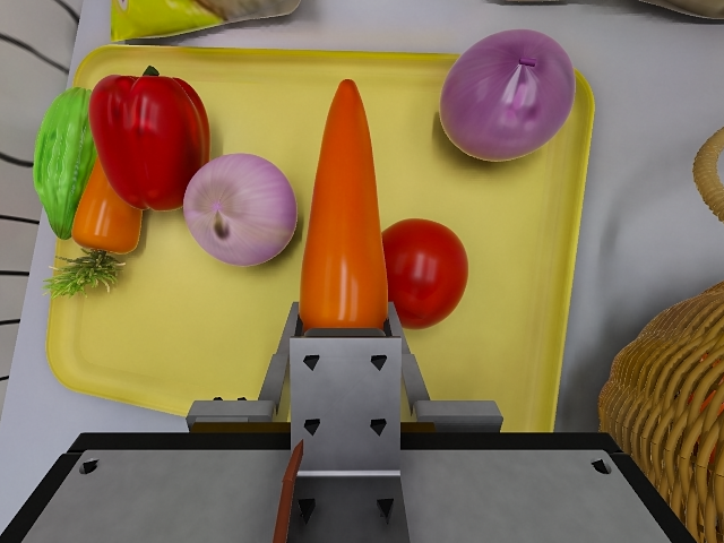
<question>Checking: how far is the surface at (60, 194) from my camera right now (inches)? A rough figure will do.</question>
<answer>Depth: 11 in.</answer>
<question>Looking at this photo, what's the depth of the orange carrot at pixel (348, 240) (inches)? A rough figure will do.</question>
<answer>Roughly 7 in.</answer>
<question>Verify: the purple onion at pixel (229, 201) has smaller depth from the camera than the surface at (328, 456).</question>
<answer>no</answer>
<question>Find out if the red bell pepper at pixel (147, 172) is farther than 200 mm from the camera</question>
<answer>yes</answer>
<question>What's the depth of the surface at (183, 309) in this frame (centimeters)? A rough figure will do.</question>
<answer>Close to 30 cm.</answer>
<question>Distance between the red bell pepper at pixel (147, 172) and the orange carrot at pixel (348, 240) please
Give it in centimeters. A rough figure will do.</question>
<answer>17 cm or so.</answer>
